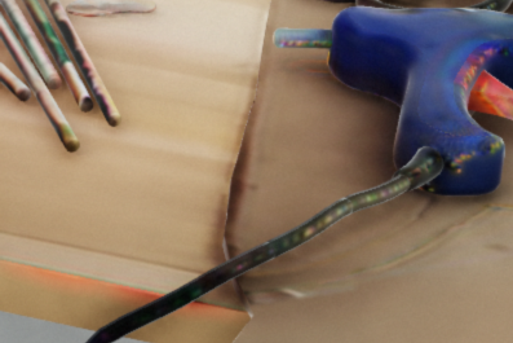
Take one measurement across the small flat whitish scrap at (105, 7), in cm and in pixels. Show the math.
Real span ≈ 3.4 cm
Opposite edges: (66, 7), (156, 7)
Span in pixels = 156 - 66 = 90 px
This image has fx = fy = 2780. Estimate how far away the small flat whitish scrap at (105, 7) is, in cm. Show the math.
Distance = focal length × real span / span in pixels = 2780 × 3.4 / 90 = 105.0 cm
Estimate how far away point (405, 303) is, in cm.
86.1
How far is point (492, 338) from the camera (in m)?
0.850
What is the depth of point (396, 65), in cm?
98.2
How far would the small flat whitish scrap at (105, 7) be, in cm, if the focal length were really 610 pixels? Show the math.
Distance = focal length × real span / span in pixels = 610 × 3.4 / 90 = 23.0 cm
